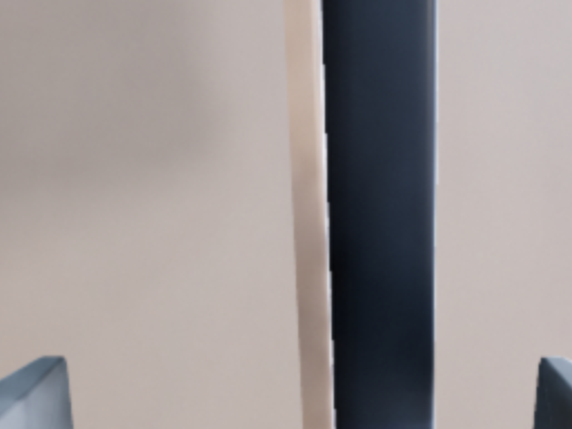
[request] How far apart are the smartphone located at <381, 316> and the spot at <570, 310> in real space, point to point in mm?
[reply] 389 mm
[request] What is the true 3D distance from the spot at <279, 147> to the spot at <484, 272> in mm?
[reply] 110 mm
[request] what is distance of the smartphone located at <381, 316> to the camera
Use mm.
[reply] 122 mm
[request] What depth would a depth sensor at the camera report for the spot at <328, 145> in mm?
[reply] 114 mm
